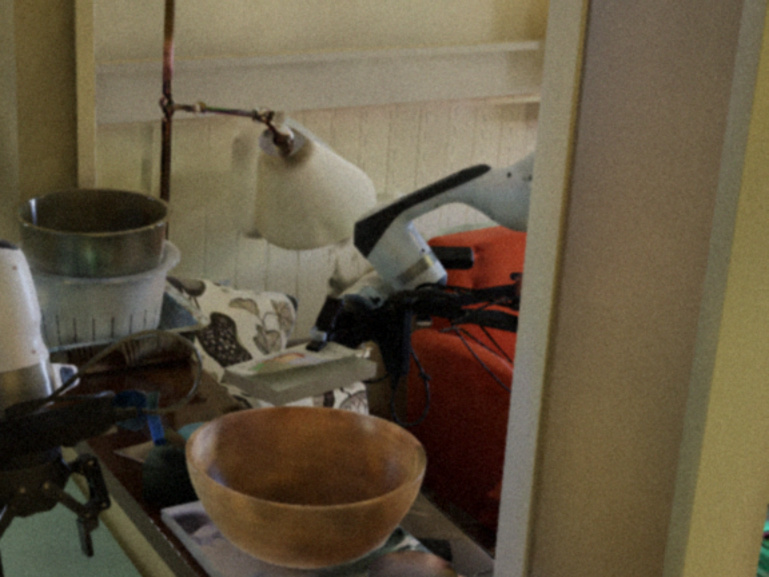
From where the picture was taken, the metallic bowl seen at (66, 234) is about 7 feet away.
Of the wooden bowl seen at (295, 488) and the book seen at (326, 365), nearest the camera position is the wooden bowl.
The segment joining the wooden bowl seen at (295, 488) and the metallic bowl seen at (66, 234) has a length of 2 feet.
